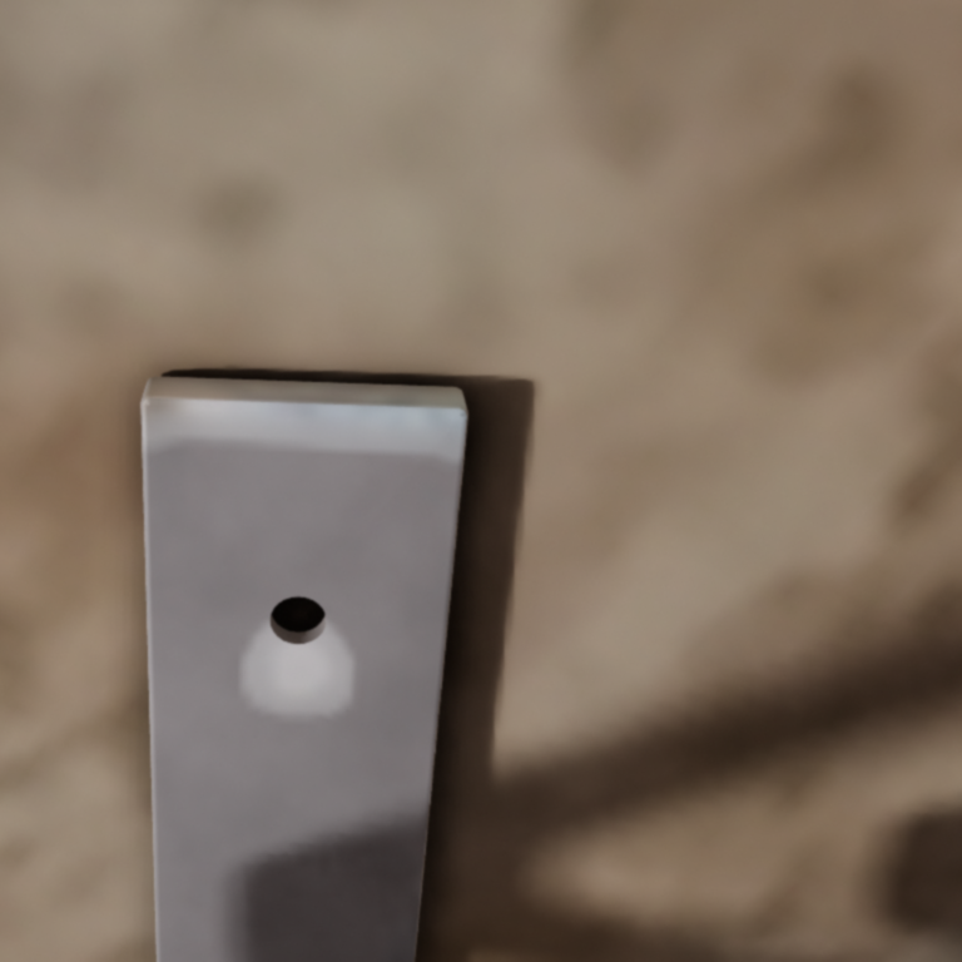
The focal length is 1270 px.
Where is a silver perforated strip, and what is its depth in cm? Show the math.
Location: (258, 849)
Endpoints: (147, 668), (443, 668)
Apparent size = 443 − 147 = 296 px
Physical size ≈ 2.2 cm
Depth = focal length × physical size ÷ apparent size = 1270 × 2.2 ÷ 296 = 9.4 cm
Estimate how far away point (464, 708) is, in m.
0.10
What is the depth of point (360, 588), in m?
0.09
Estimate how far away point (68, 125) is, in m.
0.08
